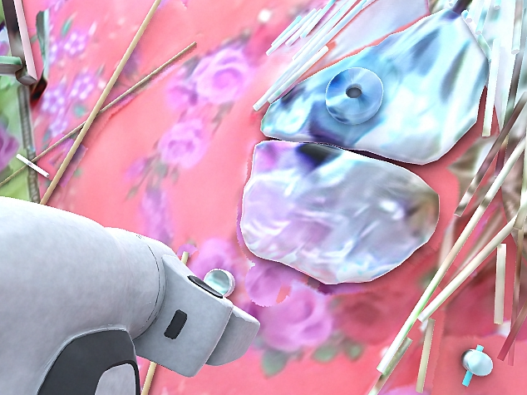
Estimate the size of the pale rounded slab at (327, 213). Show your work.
Actual size ≈ 25.4 cm
Edge pixels: (244, 189), (425, 243)
Size in the image = sqrt((425 - 244)^2 + (243 - 189)^2) = 189 px
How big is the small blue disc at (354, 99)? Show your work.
Actual size ≈ 8.1 cm
Edge pixels: (354, 67), (354, 124)
Size in the image = 124 - 67 = 57 px
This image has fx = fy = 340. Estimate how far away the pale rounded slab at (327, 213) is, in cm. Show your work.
Depth = focal length * actual size / size in the image = 340 * 25.4 / 189 = 45.7 cm
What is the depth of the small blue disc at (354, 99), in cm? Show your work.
Depth = focal length * actual size / size in the image = 340 * 8.1 / 57 = 48.3 cm
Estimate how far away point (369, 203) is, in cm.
44.4
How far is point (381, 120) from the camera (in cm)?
48.0
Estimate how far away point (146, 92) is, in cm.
60.2
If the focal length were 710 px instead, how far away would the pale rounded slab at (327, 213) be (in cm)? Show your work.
Depth = focal length * actual size / size in the image = 710 * 25.4 / 189 = 95.4 cm
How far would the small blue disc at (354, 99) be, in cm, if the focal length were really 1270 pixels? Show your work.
Depth = focal length * actual size / size in the image = 1270 * 8.1 / 57 = 180.5 cm
